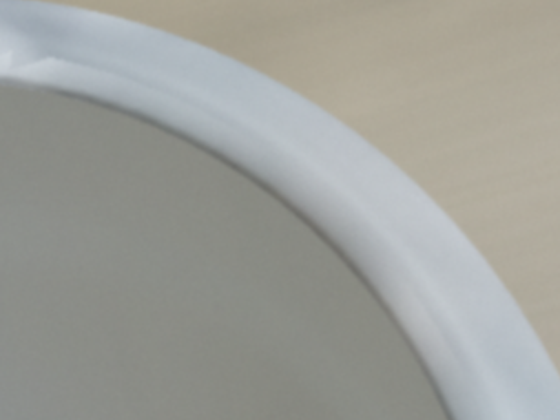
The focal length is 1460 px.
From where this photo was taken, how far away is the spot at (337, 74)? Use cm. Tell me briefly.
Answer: It's roughly 26.6 centimetres from the lens.
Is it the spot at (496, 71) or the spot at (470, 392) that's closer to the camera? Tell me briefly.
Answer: The spot at (470, 392) sits closer.
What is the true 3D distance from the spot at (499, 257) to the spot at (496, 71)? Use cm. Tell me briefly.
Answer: I'd say 3.7 centimetres.
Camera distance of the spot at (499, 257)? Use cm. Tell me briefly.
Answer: The depth is 24.3 centimetres.
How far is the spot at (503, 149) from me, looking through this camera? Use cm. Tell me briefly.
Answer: It's roughly 25.3 centimetres from the lens.
